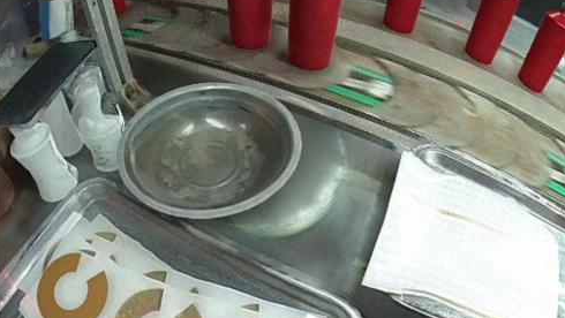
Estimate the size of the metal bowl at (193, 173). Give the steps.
Real size ~ 20.3 cm
Opposite edges: (117, 165), (300, 135)
Apparent size = sqrt((300 - 117)**2 + (165 - 135)**2) = 185 px
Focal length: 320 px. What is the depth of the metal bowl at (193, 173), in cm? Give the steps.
Depth = focal length * real size / apparent size = 320 * 20.3 / 185 = 35.1 cm
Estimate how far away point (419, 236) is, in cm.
26.8
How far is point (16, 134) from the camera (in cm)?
27.4
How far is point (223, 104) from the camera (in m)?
0.417
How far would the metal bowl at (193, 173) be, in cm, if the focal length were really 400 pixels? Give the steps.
Depth = focal length * real size / apparent size = 400 * 20.3 / 185 = 43.9 cm
